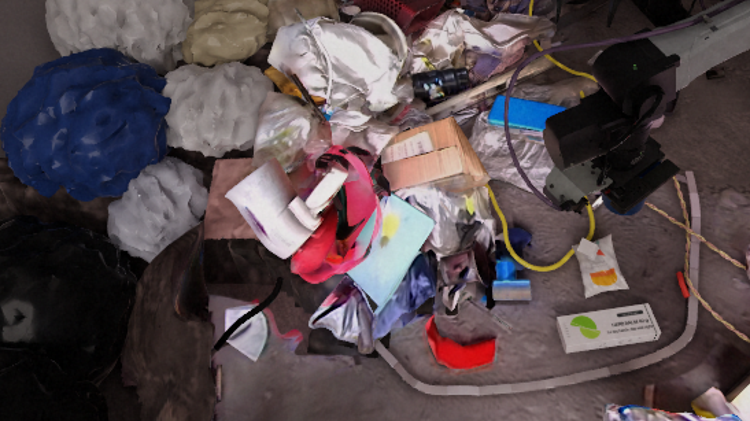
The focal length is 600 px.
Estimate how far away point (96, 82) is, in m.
1.090
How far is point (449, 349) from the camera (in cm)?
92.9
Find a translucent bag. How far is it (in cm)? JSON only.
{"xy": [287, 115], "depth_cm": 113.4}
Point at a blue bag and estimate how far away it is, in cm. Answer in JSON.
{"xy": [77, 139], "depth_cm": 101.7}
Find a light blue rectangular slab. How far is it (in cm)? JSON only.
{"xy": [403, 240], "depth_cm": 98.9}
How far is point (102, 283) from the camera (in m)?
1.005
